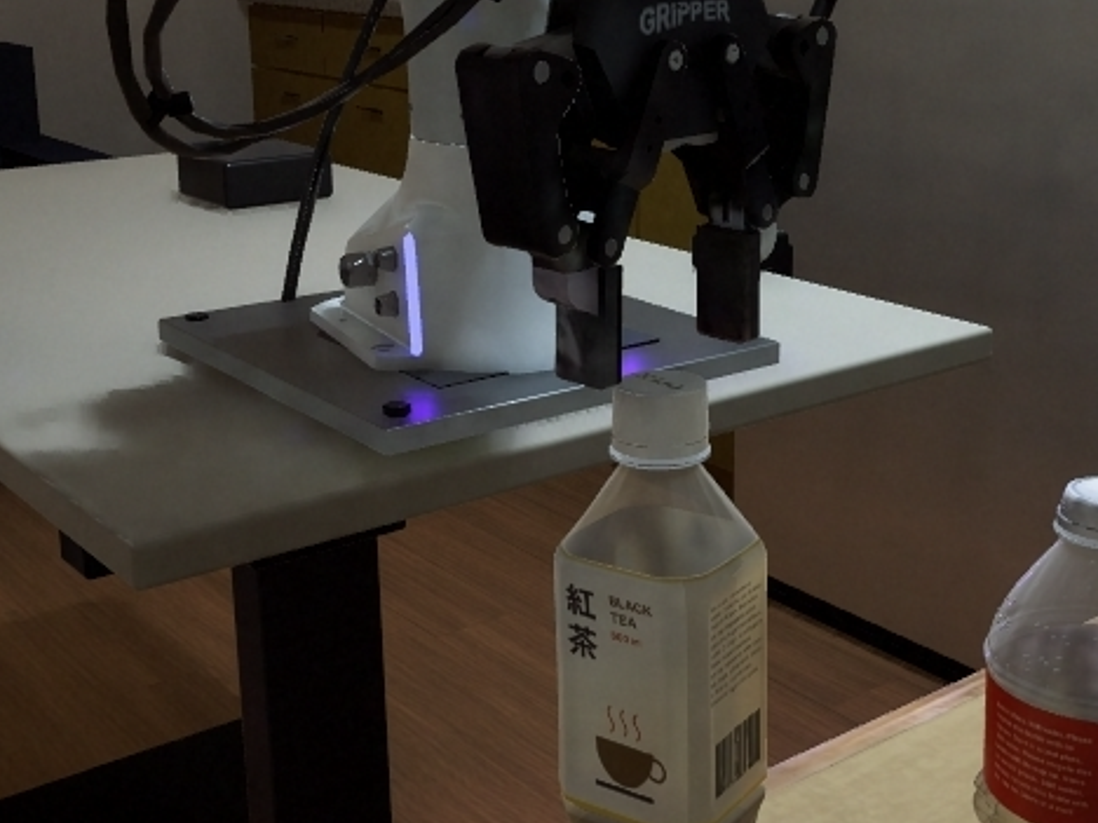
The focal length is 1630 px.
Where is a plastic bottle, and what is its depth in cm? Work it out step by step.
Location: (683, 615)
Edge pixels: (556, 640), (766, 640)
Size in pixels = 766 - 556 = 210 px
Physical size ≈ 6.9 cm
Depth = focal length × physical size / size in pixels = 1630 × 6.9 / 210 = 53.6 cm
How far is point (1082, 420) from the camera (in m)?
2.108
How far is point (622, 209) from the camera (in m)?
0.471
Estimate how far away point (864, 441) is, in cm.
242.0
